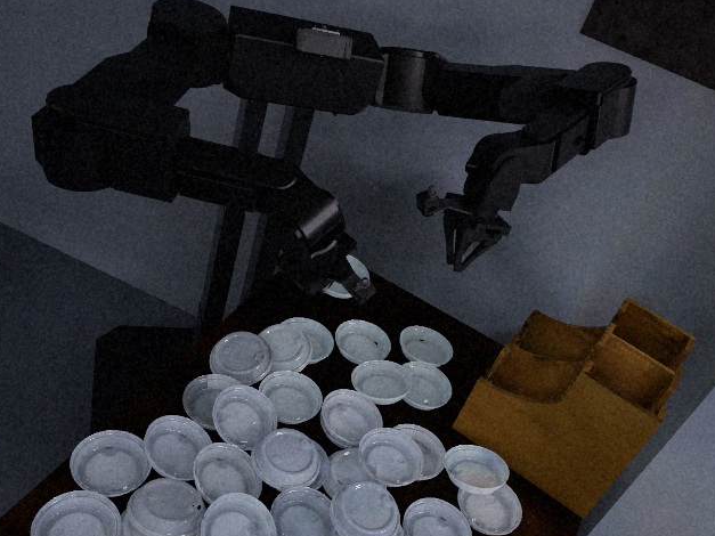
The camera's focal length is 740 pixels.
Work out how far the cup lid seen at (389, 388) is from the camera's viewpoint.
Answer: Roughly 108.5 centimetres
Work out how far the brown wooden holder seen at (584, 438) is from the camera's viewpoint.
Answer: Roughly 96.8 centimetres
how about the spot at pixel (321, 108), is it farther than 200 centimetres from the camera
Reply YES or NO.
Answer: NO
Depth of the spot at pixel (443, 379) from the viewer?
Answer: Roughly 114.7 centimetres
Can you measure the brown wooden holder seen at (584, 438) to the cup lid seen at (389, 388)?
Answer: Roughly 28.5 centimetres
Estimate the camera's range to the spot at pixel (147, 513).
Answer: Roughly 81.5 centimetres
